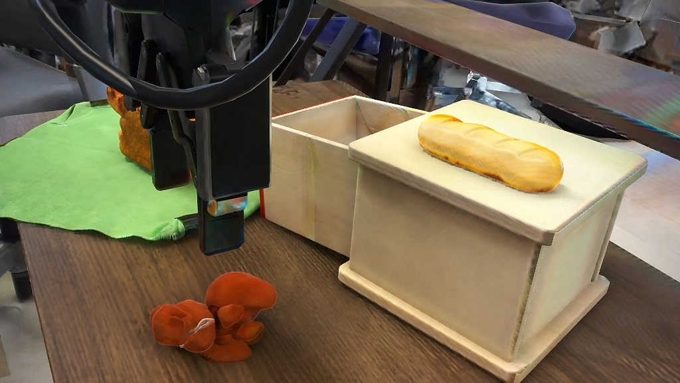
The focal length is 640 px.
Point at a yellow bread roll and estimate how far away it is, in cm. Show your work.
Location: (462, 141)
Opposite edges: (418, 128), (561, 178)
Apparent span = √((561 − 418)² + (178 − 128)²) = 151 px
Real span ≈ 9.7 cm
Distance = focal length × real span / apparent span = 640 × 9.7 / 151 = 41.1 cm
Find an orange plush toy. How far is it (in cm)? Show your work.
Location: (227, 300)
Opposite edges: (197, 352), (225, 273)
Apparent span = √((225 − 197)² + (352 − 273)²) = 84 px
Real span ≈ 5.2 cm
Distance = focal length × real span / apparent span = 640 × 5.2 / 84 = 39.6 cm
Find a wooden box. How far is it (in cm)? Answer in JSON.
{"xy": [464, 295], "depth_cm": 40.0}
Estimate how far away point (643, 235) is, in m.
1.965
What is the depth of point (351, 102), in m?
0.580
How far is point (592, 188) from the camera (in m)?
0.388
